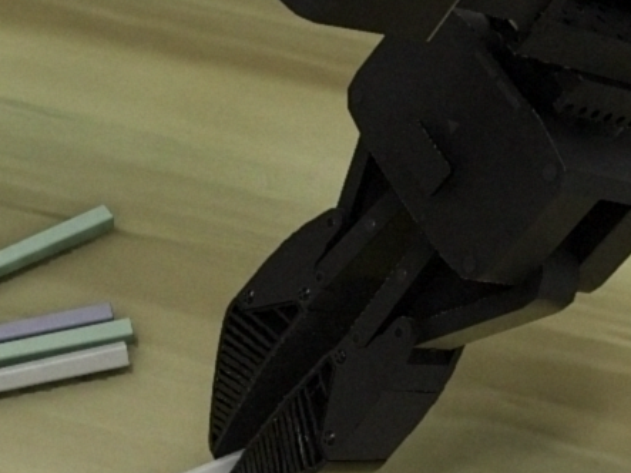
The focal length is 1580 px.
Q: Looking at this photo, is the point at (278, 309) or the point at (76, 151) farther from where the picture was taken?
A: The point at (76, 151).
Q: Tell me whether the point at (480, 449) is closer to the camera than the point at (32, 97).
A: Yes.
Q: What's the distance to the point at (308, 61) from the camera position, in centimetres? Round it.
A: 67 centimetres.
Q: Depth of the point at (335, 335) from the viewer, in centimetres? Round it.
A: 50 centimetres.
